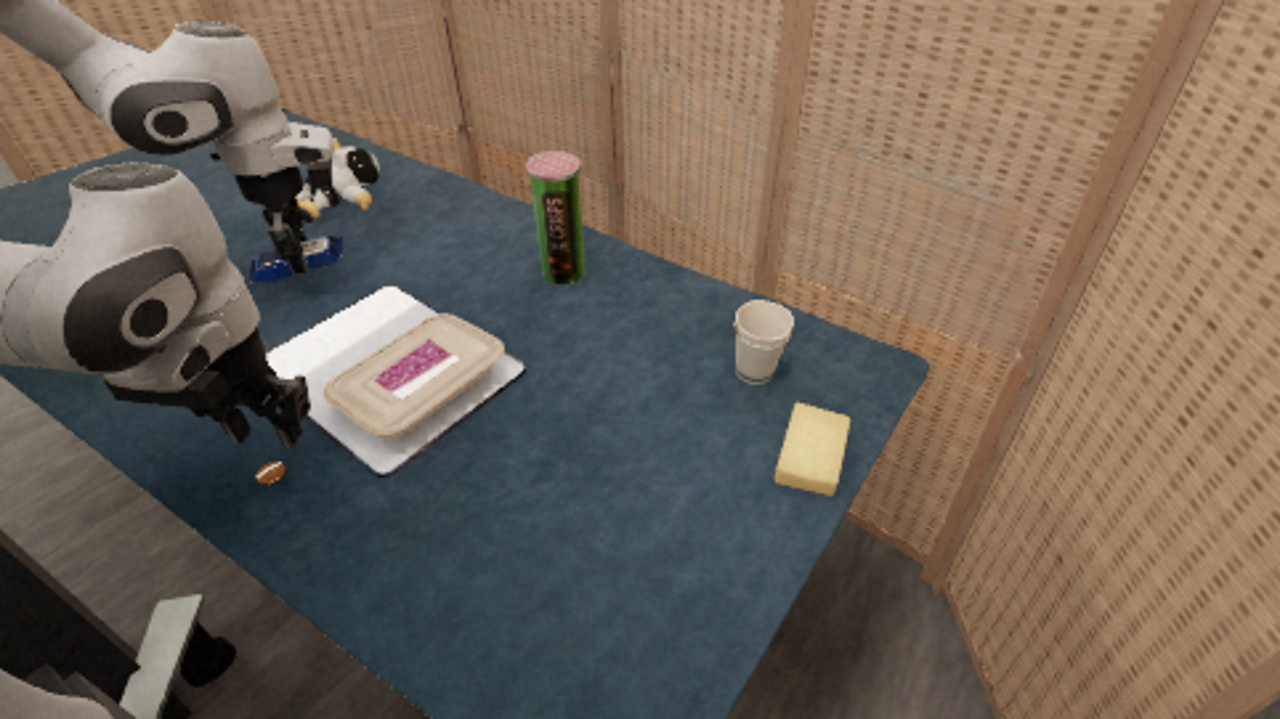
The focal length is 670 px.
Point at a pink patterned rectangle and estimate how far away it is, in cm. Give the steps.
Pixel: (426, 367)
Endpoints: (387, 389), (443, 350)
Size in the image = sqrt((443 - 387)^2 + (389 - 350)^2) = 68 px
True size: about 8.3 cm
Depth = focal length * true size / size in the image = 670 * 8.3 / 68 = 81.8 cm
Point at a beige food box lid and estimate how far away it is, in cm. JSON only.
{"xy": [455, 330], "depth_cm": 91.4}
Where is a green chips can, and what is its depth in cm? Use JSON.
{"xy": [551, 197], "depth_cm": 97.8}
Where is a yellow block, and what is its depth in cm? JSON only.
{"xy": [816, 455], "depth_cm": 82.4}
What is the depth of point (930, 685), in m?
1.326
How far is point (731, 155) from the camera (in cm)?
125.9
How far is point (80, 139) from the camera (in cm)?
155.8
